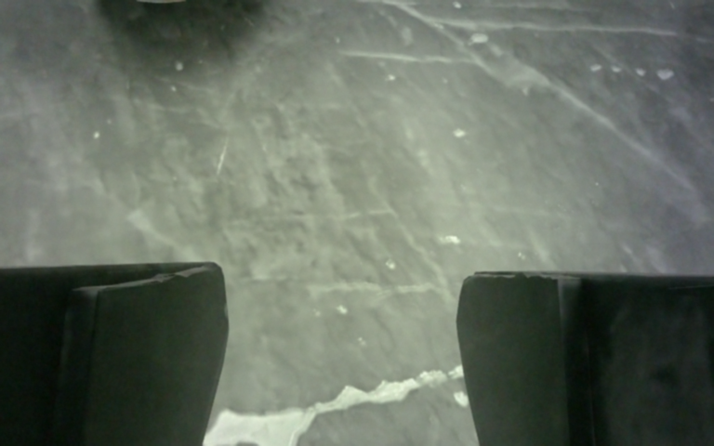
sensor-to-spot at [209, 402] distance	8.7 cm.
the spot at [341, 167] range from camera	23.7 cm.
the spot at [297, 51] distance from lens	25.5 cm.
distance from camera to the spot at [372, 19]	26.2 cm.
